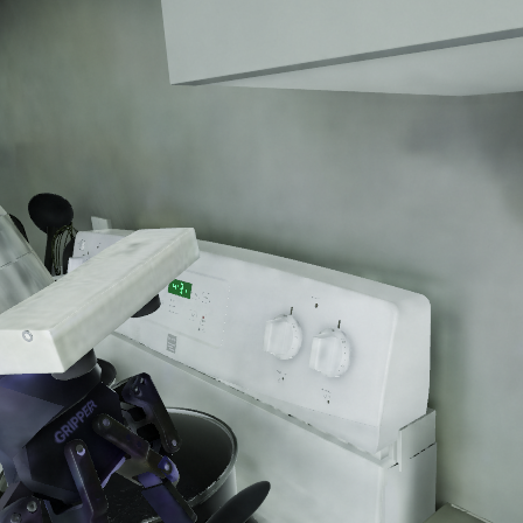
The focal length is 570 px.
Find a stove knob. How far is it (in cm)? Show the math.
Position in the image: (277, 333)
Opposite edges: (279, 358), (286, 314)
Size in the image = √((286 − 279)² + (358 − 314)²) = 45 px
Actual size ≈ 5.0 cm
Distance = focal length × actual size / size in the image = 570 × 5.0 / 45 = 63.3 cm
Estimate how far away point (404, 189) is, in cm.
61.8
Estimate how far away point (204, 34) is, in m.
0.302
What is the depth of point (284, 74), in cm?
30.7
